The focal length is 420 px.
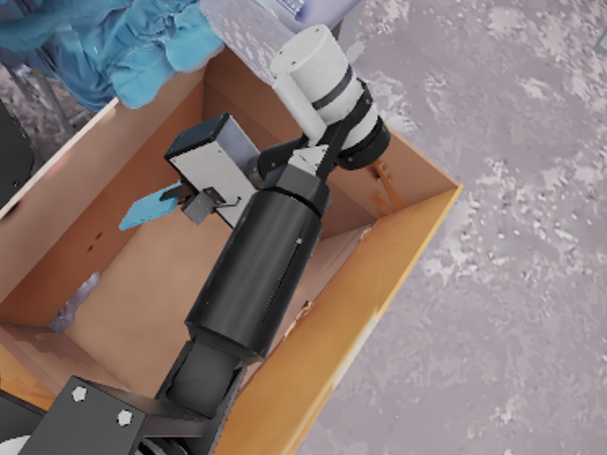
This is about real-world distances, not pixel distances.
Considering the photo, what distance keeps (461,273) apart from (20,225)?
1.366m

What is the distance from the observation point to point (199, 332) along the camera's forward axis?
279 millimetres

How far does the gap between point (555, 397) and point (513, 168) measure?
0.845 metres

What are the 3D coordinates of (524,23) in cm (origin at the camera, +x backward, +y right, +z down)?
(-195.7, 92.9, -86.9)

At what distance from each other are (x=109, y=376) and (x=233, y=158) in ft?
3.096

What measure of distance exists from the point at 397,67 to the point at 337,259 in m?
0.999

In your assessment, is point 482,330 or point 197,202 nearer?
point 197,202

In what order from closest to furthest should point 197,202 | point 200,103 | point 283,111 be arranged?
1. point 197,202
2. point 283,111
3. point 200,103

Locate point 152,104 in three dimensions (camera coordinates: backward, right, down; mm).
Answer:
(-817, -300, -240)

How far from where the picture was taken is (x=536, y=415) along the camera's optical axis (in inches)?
58.51

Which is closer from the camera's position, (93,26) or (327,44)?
(327,44)

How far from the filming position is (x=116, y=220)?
1050 millimetres

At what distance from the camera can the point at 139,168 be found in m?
0.991

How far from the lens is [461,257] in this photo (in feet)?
5.150

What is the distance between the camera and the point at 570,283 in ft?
5.463

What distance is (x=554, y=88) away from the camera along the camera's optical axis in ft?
6.240

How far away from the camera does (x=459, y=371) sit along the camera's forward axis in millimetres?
1453
